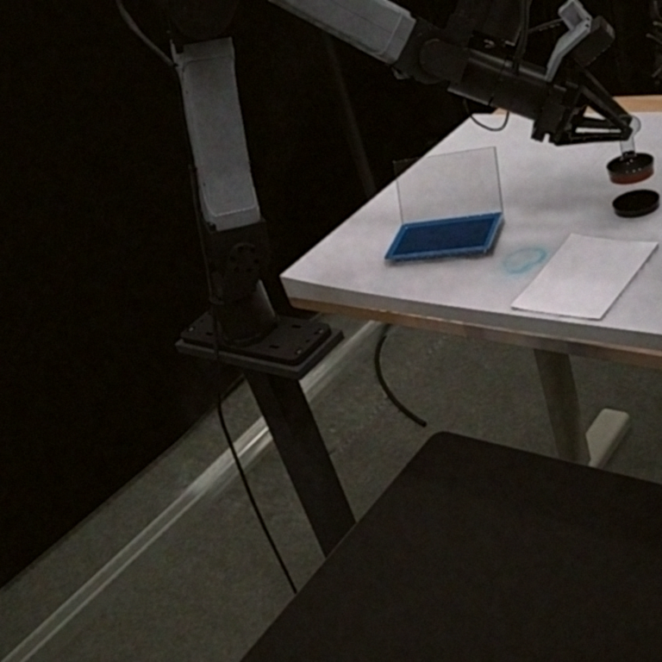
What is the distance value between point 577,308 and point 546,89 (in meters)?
0.247

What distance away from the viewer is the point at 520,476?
1015 millimetres

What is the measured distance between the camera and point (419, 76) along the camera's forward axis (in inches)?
38.00

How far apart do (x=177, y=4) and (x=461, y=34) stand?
1.023 ft

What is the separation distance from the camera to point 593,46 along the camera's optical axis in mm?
943

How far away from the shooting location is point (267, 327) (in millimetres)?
1040

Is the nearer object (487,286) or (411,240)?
(487,286)

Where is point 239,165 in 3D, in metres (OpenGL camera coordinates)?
(-0.096, 0.174, -0.955)

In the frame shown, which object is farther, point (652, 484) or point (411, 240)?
point (411, 240)

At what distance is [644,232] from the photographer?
3.326ft

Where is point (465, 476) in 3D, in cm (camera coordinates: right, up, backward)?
(15.5, -16.6, -104.2)

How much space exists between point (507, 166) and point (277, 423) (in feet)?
1.597

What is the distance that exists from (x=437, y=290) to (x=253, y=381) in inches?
9.60

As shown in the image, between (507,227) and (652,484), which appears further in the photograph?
(507,227)

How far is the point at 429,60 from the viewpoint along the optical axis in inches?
37.60

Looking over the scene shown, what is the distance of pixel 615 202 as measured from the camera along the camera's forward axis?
107.6 cm

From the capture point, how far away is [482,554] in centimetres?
93.7
